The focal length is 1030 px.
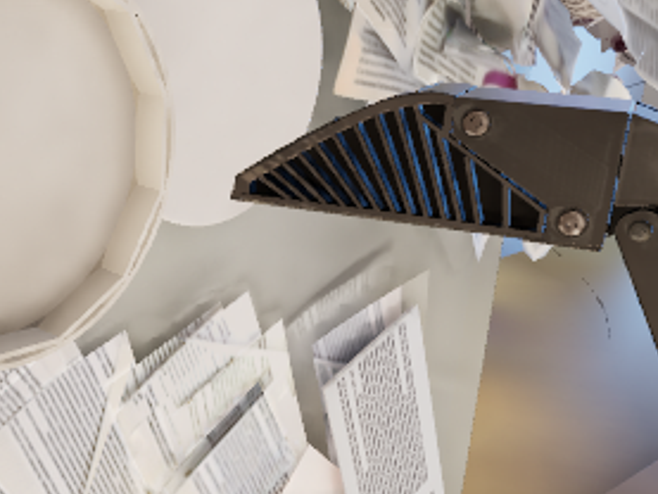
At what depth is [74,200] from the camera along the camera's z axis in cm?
24.6

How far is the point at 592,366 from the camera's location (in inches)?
60.52

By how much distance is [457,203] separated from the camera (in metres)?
0.20

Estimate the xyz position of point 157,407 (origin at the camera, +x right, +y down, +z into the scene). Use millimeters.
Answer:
(-66, 62, 394)

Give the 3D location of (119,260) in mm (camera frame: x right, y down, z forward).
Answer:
(-52, 3, 254)

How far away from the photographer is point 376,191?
0.21 m

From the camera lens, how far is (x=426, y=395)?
0.52 meters

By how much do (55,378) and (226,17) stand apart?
136 millimetres

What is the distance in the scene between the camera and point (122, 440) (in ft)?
1.27

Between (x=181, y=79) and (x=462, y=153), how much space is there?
0.15m

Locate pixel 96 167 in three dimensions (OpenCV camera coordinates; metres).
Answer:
(-0.057, -0.020, 0.249)

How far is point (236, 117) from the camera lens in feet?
1.18

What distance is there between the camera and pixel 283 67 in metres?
0.37

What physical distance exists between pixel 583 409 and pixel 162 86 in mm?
1227

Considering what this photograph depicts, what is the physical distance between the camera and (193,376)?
405 millimetres
